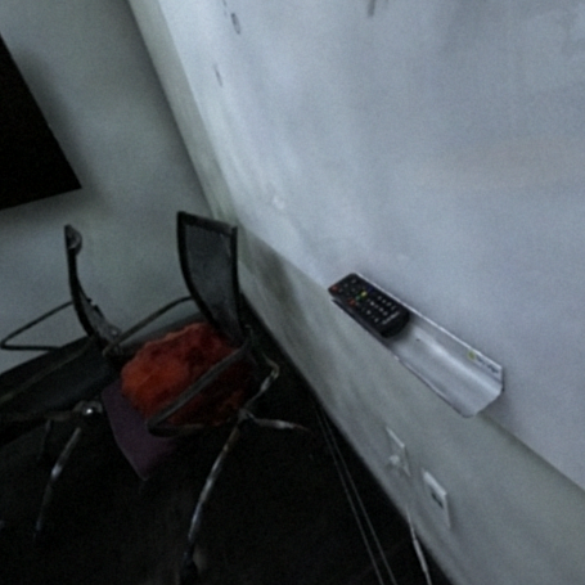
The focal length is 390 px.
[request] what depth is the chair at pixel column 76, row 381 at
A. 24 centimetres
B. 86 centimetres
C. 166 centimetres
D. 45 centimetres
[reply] C
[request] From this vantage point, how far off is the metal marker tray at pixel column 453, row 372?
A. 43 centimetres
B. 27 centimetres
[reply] A
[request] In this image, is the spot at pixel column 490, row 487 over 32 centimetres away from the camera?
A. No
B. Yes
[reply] B
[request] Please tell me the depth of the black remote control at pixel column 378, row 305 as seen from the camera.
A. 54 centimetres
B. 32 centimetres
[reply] A
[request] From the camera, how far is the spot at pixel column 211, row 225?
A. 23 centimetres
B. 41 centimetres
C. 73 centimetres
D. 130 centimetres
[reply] D
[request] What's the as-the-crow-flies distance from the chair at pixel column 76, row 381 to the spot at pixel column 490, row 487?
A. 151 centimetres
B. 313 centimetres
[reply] A
